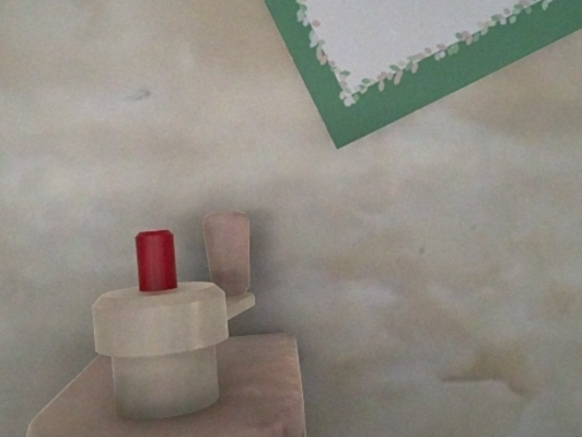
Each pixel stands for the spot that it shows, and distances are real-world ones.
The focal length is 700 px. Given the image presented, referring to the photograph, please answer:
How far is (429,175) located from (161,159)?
0.078m

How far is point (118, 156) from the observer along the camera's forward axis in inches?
8.04

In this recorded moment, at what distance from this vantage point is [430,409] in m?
0.210

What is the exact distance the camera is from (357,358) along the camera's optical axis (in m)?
0.209

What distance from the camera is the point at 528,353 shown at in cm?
21.0

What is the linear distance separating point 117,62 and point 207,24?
0.093ft

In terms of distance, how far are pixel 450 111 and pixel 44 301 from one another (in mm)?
131

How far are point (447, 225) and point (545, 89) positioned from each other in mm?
48

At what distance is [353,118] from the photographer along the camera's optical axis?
20.4 cm

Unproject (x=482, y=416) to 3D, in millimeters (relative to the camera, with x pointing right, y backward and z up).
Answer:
(57, -210, -58)

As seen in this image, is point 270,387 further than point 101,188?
No

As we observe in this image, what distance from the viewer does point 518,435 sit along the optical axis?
211 millimetres

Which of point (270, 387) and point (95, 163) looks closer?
point (270, 387)

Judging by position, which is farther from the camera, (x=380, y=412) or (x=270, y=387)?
(x=380, y=412)

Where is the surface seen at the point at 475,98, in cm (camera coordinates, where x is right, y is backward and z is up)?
(5.3, -20.5, 3.5)

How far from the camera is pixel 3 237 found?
205 millimetres

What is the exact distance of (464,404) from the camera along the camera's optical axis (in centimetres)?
21.0

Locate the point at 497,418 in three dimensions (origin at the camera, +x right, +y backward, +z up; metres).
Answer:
(0.061, -0.210, -0.059)

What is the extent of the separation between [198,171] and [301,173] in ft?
0.098

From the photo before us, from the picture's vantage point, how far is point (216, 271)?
0.182m
